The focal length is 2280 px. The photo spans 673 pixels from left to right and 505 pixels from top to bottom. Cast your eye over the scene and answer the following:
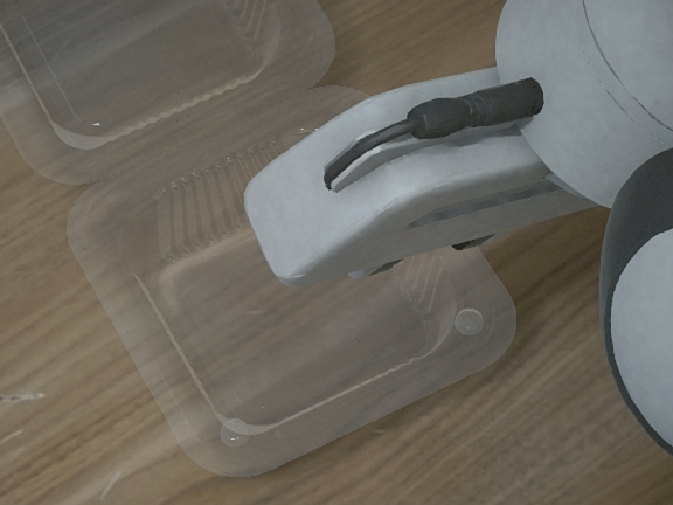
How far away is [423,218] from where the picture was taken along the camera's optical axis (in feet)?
2.327

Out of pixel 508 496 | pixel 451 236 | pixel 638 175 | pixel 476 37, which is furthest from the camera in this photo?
pixel 476 37

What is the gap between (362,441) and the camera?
877 millimetres

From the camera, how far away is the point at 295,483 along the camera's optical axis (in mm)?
868

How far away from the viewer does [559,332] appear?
0.901m

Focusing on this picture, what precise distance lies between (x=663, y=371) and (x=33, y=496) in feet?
1.205

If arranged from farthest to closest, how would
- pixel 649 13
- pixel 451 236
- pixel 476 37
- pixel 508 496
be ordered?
pixel 476 37, pixel 508 496, pixel 451 236, pixel 649 13

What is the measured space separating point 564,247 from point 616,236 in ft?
1.133

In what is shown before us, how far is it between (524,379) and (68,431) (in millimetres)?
178

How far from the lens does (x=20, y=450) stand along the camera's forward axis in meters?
0.876

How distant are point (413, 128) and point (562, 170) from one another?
0.058 metres

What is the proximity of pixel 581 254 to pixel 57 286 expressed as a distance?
0.211m

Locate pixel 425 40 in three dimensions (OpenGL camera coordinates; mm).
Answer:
(38, 91, -979)

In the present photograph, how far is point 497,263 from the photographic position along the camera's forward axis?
0.919m

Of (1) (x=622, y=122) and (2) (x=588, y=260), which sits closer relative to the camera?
(1) (x=622, y=122)

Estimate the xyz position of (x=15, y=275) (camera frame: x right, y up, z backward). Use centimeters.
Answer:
(-12.9, -0.9, -91.8)

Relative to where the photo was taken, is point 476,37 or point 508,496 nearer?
point 508,496

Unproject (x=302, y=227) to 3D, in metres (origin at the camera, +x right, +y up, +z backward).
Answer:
(-0.011, 0.008, -0.696)

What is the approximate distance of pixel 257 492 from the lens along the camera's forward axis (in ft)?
2.840

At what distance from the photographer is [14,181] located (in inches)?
37.09

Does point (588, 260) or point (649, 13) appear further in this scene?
point (588, 260)

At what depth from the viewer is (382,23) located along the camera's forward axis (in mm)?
984

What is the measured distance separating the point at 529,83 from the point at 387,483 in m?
0.234
